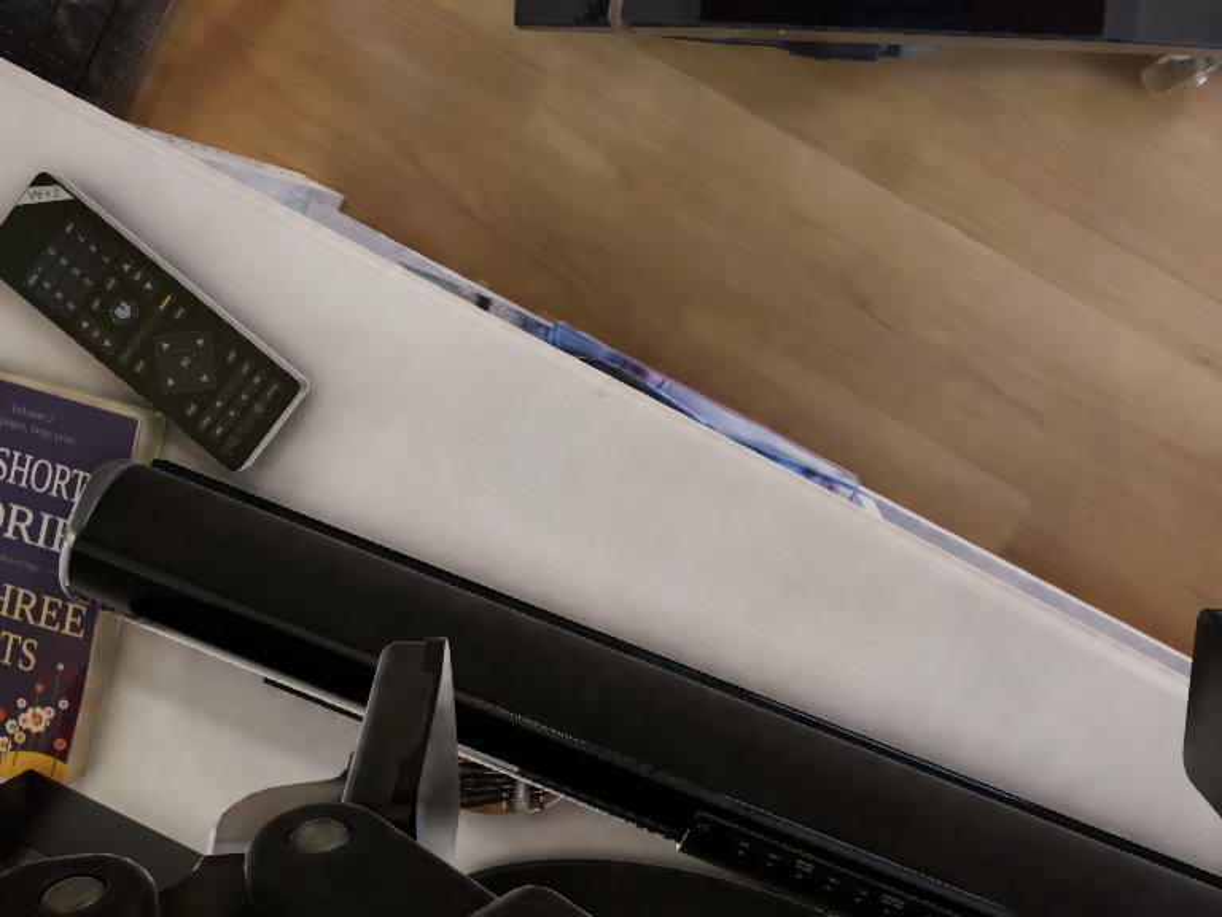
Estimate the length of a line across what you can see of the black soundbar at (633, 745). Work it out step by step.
Physical size ≈ 7.6 cm
Endpoints: (606, 815), (668, 658)
Size in pixels = √((668 - 606)² + (815 - 658)²) = 169 px
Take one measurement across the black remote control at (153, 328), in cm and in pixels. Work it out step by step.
Physical size ≈ 16.2 cm
Endpoints: (11, 210), (275, 431)
Size in pixels = √((275 - 11)² + (431 - 210)²) = 344 px
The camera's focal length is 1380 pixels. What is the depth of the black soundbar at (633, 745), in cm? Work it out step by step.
Depth = focal length × physical size / size in pixels = 1380 × 7.6 / 169 = 62.1 cm
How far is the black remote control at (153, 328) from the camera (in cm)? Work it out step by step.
Depth = focal length × physical size / size in pixels = 1380 × 16.2 / 344 = 65.0 cm
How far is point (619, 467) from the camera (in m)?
0.648
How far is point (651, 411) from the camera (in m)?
0.645
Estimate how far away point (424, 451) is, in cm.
65.9
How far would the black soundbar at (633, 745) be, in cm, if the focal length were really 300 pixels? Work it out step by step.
Depth = focal length × physical size / size in pixels = 300 × 7.6 / 169 = 13.5 cm
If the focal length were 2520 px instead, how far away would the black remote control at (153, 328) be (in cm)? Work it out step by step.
Depth = focal length × physical size / size in pixels = 2520 × 16.2 / 344 = 118.7 cm
